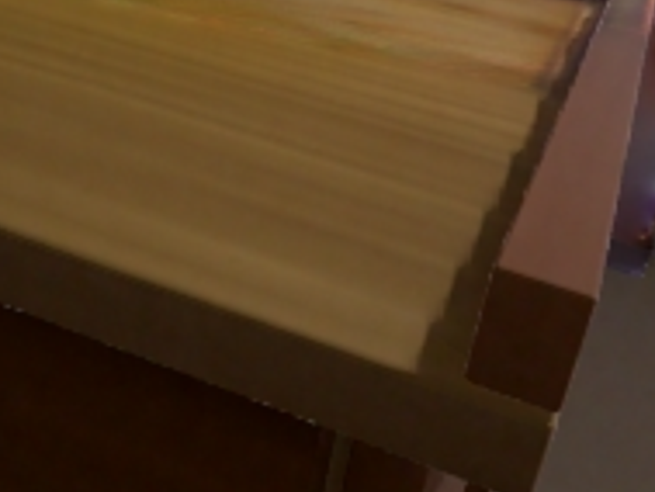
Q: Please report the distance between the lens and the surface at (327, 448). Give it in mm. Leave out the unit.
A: 202
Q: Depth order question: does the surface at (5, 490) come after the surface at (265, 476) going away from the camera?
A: Yep.
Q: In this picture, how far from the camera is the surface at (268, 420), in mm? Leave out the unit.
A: 193
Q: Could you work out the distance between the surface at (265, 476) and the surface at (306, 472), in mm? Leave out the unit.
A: 10
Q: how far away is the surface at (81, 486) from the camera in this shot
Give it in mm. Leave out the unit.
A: 221
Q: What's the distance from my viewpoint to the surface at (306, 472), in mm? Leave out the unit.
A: 195
